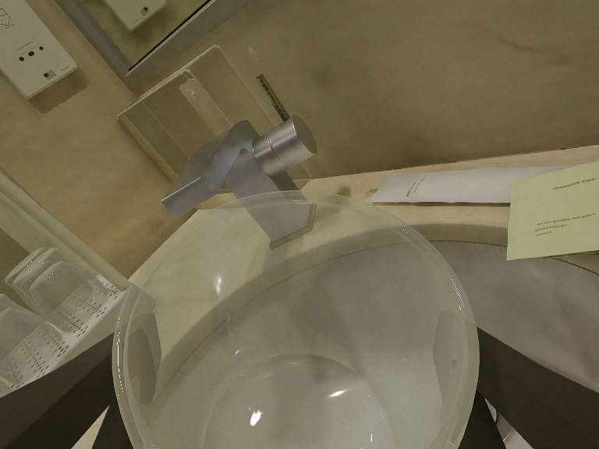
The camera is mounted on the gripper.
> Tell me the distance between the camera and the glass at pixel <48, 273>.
Around 51.2 cm
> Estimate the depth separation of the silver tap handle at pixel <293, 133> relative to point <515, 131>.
Around 6.8 cm
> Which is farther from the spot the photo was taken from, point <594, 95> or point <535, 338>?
Point <535, 338>
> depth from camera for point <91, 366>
Around 8.0 cm
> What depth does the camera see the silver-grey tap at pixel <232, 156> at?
Around 39.5 cm
